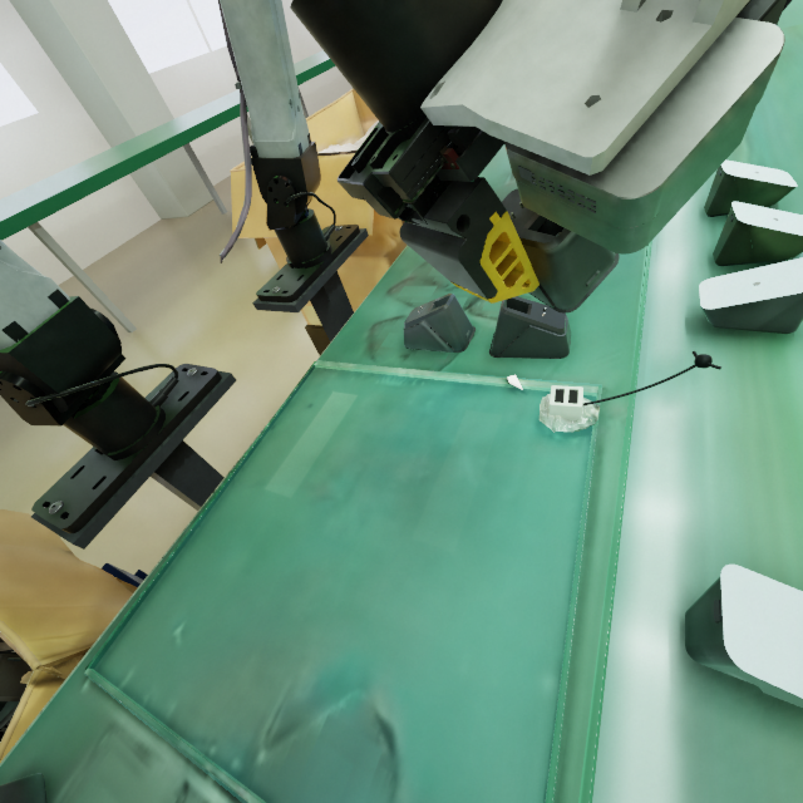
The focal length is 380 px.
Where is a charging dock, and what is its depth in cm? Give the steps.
Position in the image: (764, 300)
Edges: (750, 268), (750, 330)
Span in pixels = 330 - 268 = 62 px
Real span: about 4.9 cm
Depth = focal length * real span / span in pixels = 380 * 4.9 / 62 = 30.0 cm
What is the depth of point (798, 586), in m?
0.194
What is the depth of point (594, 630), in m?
0.193
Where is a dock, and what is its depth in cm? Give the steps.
Position in the image: (547, 338)
Edges: (495, 326), (570, 329)
Span in pixels = sqrt((570 - 495)^2 + (329 - 326)^2) = 75 px
Real span: about 6.3 cm
Depth = focal length * real span / span in pixels = 380 * 6.3 / 75 = 31.9 cm
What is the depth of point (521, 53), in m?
0.091
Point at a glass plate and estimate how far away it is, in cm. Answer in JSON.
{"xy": [316, 594], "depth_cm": 23.9}
